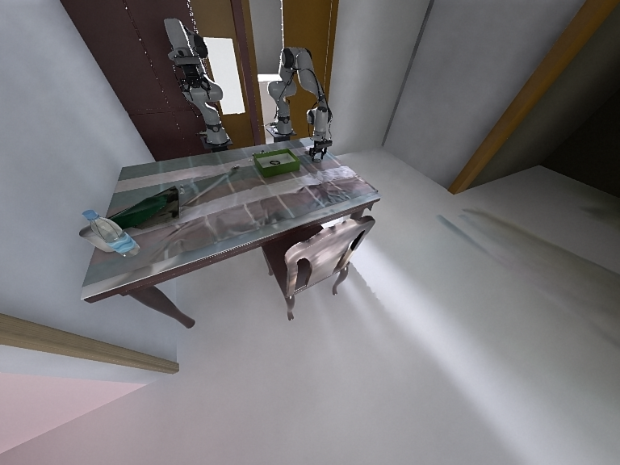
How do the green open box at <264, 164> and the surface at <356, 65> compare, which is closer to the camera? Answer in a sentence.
Depth-wise, of the green open box at <264, 164> and the surface at <356, 65>, the nearer is the green open box at <264, 164>.
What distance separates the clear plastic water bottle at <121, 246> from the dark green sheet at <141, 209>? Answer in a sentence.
The distance of the clear plastic water bottle at <121, 246> from the dark green sheet at <141, 209> is about 0.24 m.
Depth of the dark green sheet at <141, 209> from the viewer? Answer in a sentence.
Seen from the camera, the dark green sheet at <141, 209> lies at a depth of 0.90 m.
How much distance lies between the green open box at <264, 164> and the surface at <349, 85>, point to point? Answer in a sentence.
In the real scene, the green open box at <264, 164> and the surface at <349, 85> are separated by 2.01 m, point to point.
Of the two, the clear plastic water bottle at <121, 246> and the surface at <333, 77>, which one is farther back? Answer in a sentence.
As for the clear plastic water bottle at <121, 246> and the surface at <333, 77>, the farther away is the surface at <333, 77>.
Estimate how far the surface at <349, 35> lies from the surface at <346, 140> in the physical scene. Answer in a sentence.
The surface at <346, 140> and the surface at <349, 35> sit about 1.22 m from each other.
